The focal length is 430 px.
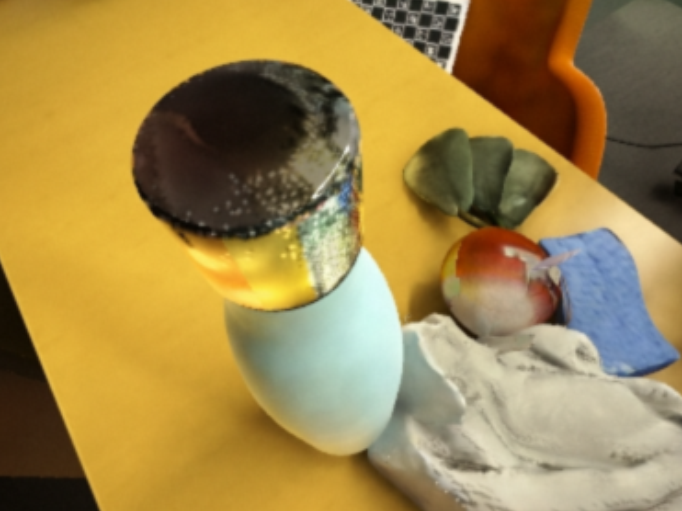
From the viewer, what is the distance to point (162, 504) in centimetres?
27.8

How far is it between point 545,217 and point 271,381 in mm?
315

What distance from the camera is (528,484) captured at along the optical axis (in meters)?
0.208

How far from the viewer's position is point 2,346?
710mm

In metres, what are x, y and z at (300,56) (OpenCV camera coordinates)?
(-0.045, -0.224, 0.479)

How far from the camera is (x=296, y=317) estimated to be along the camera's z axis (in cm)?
9.2

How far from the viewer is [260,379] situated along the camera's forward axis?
124 millimetres

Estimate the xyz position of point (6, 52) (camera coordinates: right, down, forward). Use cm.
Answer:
(-40.0, -24.3, 51.5)

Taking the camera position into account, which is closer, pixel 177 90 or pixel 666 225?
pixel 177 90

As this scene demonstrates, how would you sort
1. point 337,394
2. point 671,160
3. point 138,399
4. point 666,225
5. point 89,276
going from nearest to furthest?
point 337,394 → point 138,399 → point 89,276 → point 666,225 → point 671,160

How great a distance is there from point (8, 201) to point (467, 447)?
1.474ft

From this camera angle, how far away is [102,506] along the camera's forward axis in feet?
0.920

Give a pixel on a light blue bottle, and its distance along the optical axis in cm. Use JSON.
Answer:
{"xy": [315, 381], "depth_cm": 11.8}

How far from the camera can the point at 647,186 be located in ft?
4.083

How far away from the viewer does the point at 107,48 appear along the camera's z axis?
0.507 metres

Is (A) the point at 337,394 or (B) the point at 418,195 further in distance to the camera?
(B) the point at 418,195

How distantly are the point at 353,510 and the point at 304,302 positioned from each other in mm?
240
